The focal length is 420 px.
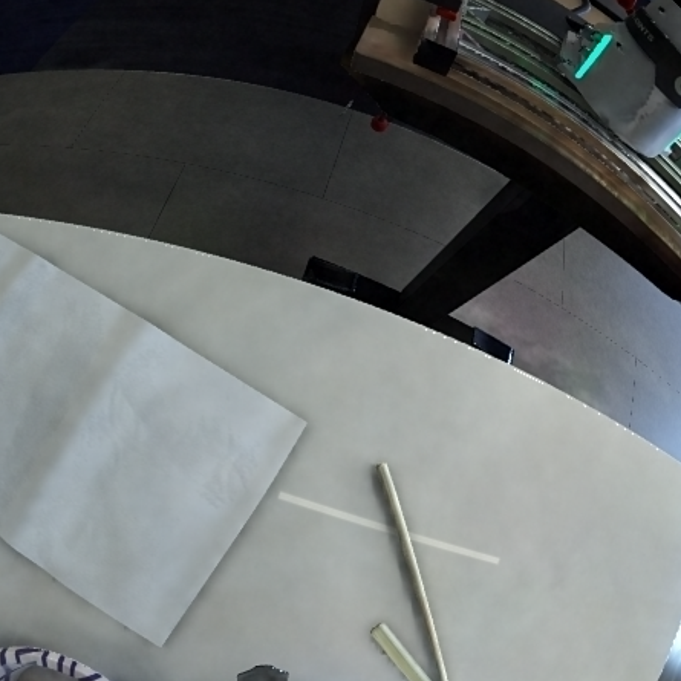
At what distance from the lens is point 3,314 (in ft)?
0.711

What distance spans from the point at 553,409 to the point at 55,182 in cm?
152.6

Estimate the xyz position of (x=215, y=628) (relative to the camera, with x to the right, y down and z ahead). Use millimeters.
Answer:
(-71, 175, 201)

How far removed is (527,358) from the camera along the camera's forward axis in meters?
1.322

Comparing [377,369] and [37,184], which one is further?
[37,184]

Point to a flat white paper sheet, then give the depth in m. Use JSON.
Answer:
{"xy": [19, 377], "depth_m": 0.211}

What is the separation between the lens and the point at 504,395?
0.930 ft

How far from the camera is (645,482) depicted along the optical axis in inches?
11.95

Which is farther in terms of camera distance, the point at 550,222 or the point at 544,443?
the point at 550,222

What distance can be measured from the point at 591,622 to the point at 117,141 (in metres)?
1.676

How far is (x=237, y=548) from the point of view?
0.218 metres

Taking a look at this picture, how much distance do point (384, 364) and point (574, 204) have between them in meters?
0.416

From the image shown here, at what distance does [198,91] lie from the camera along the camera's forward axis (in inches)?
53.03

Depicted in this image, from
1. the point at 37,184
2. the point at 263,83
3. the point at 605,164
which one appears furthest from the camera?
the point at 263,83

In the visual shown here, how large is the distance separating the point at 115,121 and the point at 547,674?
178.0 cm

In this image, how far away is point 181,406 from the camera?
231 millimetres

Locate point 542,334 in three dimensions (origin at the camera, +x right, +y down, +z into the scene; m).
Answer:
(0.714, -0.051, 1.364)

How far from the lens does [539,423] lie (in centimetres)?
28.6
